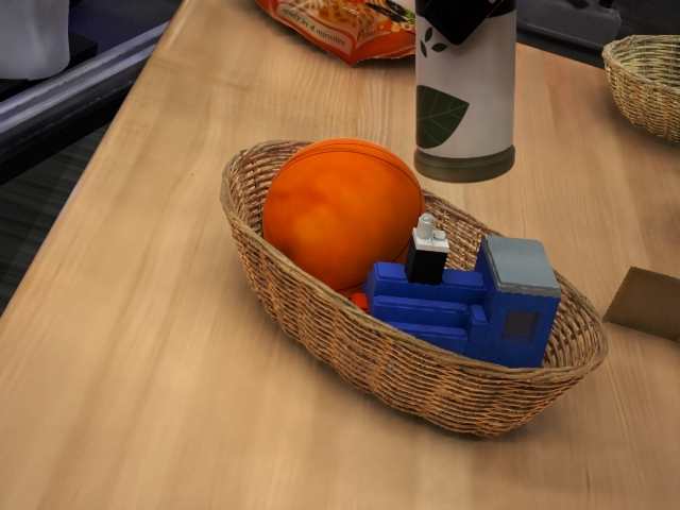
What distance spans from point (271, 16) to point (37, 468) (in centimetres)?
61.2

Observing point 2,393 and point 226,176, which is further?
point 226,176

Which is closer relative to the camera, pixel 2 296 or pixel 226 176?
pixel 226 176

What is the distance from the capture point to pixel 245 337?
664 millimetres

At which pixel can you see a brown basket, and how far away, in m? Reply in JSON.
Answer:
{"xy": [286, 296], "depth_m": 0.643}

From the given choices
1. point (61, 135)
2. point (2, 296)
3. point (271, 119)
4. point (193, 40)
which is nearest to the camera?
point (271, 119)

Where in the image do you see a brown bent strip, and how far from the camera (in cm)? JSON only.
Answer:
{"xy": [646, 301], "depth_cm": 77.9}

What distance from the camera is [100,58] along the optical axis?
44.11 inches

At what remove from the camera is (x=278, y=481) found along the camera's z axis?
22.65 inches

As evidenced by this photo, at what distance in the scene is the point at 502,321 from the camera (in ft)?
2.097

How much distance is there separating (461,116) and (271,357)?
0.161 m

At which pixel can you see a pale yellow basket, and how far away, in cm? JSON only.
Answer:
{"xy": [636, 87], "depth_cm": 105.3}

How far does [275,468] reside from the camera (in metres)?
0.583

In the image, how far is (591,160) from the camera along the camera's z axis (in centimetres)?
101.0

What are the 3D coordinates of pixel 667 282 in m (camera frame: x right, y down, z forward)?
(0.192, 0.016, 0.769)

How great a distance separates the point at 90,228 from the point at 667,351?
0.346 metres

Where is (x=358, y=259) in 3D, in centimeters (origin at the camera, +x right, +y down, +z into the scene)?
(0.9, 0.2, 66.4)

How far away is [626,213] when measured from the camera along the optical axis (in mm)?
943

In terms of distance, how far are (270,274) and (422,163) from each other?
9.9cm

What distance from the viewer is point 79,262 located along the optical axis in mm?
678
